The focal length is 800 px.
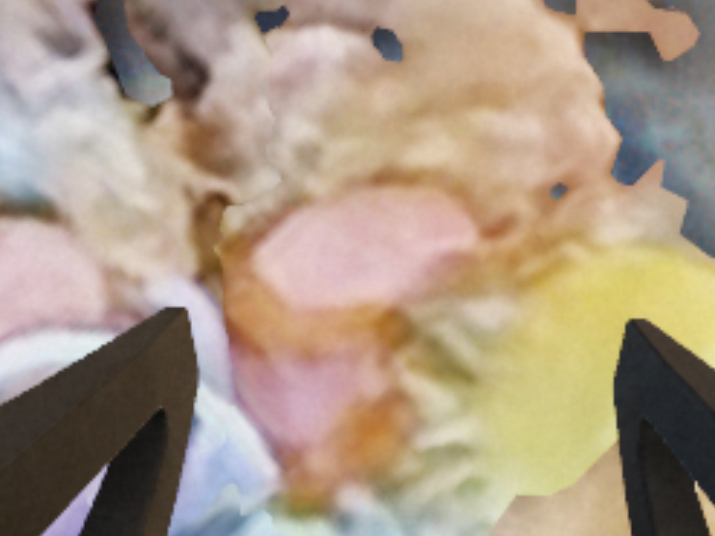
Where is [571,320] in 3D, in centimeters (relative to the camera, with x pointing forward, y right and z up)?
(15.4, 4.3, -1.0)

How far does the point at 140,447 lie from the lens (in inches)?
4.26

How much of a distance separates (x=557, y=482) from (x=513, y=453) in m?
0.012

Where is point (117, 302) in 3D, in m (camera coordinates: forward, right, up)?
(0.157, -0.044, -0.007)

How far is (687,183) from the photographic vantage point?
0.483 feet

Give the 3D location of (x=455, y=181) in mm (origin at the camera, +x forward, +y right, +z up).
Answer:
(159, 21, 17)

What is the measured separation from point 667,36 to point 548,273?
0.173ft

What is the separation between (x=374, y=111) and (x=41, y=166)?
64 mm

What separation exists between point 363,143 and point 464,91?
2.4 centimetres

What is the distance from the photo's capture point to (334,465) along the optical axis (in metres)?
0.149

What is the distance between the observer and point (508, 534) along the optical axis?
0.159m

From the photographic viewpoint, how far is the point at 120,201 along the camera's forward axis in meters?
0.160

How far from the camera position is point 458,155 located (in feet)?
0.501

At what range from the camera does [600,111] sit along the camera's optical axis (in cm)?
14.2

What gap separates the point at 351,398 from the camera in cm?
15.0

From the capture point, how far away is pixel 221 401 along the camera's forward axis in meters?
0.152
